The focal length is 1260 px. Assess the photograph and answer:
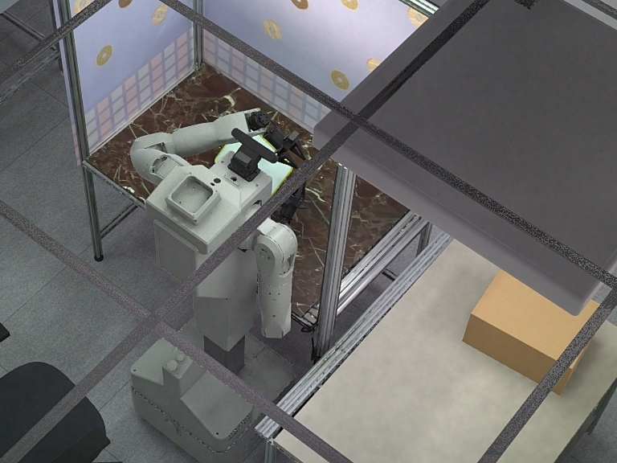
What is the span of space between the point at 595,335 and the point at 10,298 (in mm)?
2494

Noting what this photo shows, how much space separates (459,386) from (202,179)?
1.27 meters

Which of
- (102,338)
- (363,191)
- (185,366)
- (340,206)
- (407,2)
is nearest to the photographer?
(340,206)

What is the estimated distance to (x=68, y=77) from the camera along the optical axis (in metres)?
4.63

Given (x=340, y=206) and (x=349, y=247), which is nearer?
(x=340, y=206)

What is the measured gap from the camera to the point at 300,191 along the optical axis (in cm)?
466.6

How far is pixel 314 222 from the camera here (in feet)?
15.99

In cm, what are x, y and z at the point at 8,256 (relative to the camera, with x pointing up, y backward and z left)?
(-10.9, -559.2, 133.3)

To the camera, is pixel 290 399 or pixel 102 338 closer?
pixel 290 399

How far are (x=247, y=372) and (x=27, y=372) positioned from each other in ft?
2.86

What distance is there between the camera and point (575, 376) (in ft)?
14.98

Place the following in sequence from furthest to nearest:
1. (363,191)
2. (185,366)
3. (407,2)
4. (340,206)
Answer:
(363,191)
(185,366)
(407,2)
(340,206)

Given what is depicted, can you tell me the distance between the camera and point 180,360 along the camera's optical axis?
460.1 cm

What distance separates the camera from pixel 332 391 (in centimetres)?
447.2

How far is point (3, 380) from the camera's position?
4.71 meters

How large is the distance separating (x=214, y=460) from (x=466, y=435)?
41.94 inches

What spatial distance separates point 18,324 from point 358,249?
1.58 m

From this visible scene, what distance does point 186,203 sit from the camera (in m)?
3.94

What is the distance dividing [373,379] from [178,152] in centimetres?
108.4

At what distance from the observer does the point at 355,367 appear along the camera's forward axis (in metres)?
4.53

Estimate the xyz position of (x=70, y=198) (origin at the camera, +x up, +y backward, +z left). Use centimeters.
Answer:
(15.3, -579.2, 109.6)

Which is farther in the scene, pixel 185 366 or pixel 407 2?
pixel 185 366

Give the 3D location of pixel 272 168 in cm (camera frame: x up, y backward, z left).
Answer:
(24.3, -485.4, 13.8)
